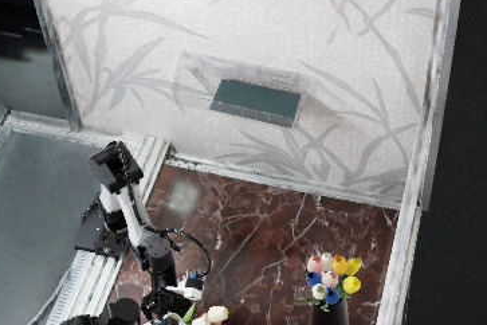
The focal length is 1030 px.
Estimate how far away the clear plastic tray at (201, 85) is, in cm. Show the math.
Actual size ≈ 34.6 cm
Opposite edges: (174, 76), (302, 105)
Size in the image = √((302 - 174)² + (105 - 76)²) = 131 px
Depth = focal length · actual size / size in the image = 1030 · 34.6 / 131 = 272.0 cm
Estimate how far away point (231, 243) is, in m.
2.770
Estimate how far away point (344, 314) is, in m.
2.446
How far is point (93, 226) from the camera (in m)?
2.815
